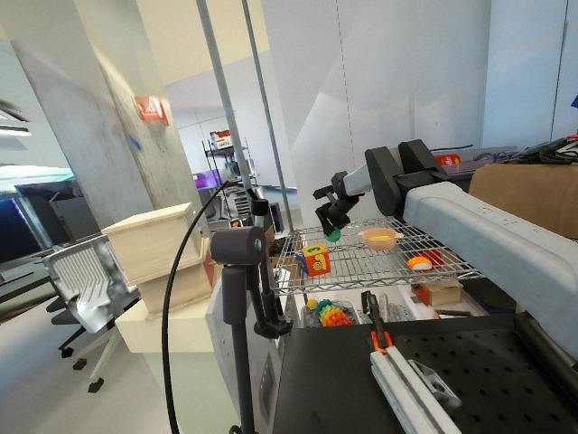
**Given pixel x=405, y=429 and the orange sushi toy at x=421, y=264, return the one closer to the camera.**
pixel x=405, y=429

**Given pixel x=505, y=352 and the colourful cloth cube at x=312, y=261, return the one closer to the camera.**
pixel x=505, y=352

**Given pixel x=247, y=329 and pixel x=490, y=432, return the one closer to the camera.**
pixel x=490, y=432

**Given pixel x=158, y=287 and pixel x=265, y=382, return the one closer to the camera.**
pixel x=158, y=287

